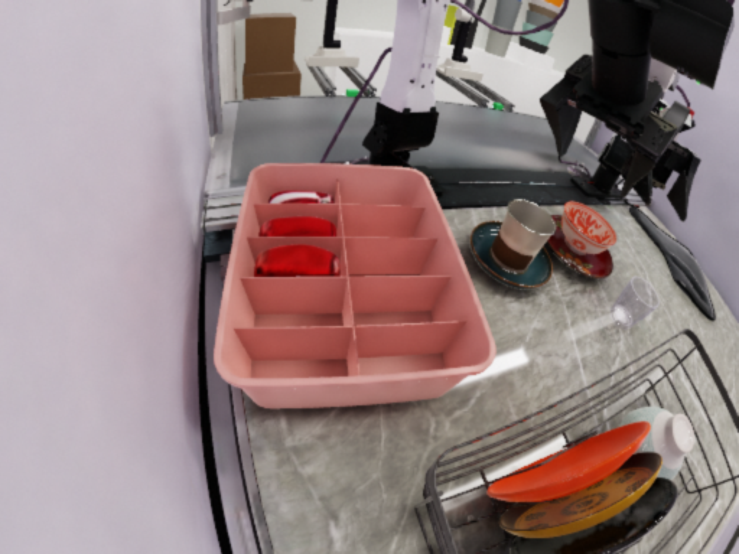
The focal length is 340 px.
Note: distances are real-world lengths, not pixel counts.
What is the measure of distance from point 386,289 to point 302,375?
0.13 m

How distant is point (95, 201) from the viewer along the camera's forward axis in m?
0.15

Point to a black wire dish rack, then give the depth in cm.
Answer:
(436, 504), 16.9 cm

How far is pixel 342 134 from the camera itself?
693mm

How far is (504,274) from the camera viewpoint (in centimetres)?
46.2

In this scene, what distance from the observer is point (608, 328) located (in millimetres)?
431

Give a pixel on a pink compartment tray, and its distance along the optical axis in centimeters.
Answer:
[302,339], 30.9 centimeters

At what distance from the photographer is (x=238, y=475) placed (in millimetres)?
283

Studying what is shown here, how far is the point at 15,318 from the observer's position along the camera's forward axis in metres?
0.07

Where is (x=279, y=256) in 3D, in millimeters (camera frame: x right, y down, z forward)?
(-94, -22, 345)

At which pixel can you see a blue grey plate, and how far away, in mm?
[511, 279], 458 mm

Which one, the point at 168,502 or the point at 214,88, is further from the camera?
the point at 214,88

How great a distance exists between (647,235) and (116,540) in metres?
1.02

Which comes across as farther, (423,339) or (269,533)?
(423,339)

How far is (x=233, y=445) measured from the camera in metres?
0.30

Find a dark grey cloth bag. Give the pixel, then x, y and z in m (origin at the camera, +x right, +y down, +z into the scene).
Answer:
(676, 260), at (0.733, -0.040, 0.575)

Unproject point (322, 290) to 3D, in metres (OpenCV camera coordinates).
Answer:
(-0.049, 0.014, 0.351)

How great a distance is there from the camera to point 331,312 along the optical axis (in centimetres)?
38.3

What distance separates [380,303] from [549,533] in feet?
0.94

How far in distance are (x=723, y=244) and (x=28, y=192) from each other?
122.5cm

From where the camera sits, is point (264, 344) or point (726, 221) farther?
point (726, 221)
